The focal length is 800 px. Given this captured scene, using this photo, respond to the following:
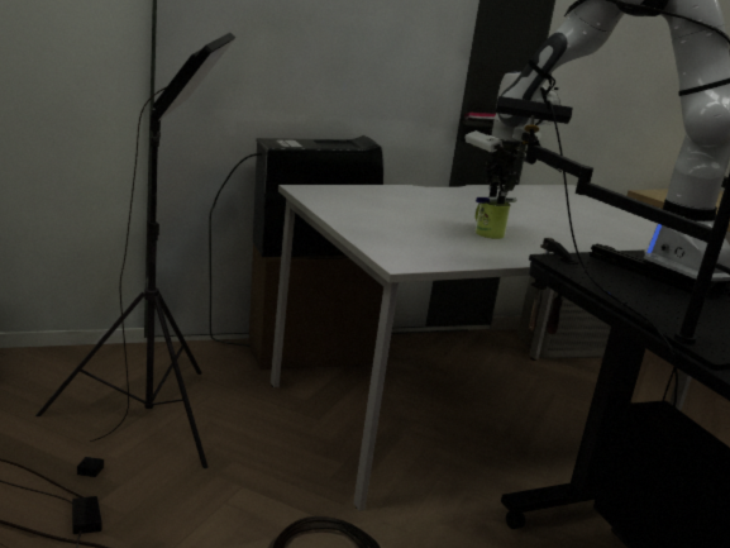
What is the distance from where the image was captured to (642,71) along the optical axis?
333.0cm

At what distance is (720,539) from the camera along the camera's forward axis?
1.784 metres

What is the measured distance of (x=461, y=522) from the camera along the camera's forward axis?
87.17 inches

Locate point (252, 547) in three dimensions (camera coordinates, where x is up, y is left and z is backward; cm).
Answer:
(-69.4, 28.6, -200.2)

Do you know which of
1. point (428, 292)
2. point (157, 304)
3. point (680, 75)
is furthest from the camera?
point (428, 292)

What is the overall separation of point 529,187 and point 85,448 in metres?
1.770

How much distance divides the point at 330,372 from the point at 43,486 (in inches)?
45.05

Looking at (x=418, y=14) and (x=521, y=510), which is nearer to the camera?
(x=521, y=510)

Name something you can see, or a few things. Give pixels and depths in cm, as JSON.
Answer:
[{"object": "green mug", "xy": [487, 225], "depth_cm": 228.6}, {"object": "power brick", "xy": [85, 522], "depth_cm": 196.3}]

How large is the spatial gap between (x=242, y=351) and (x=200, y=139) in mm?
806

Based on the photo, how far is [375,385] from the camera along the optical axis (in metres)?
2.072

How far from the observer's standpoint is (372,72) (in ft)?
9.657

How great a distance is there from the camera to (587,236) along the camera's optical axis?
96.24 inches

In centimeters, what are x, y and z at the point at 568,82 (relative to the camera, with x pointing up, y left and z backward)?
(75.6, -80.7, -323.8)

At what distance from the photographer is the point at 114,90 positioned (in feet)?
8.741

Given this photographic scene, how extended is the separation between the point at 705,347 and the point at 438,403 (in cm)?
138.3

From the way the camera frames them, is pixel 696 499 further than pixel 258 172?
No

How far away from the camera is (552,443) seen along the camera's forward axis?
2685 millimetres
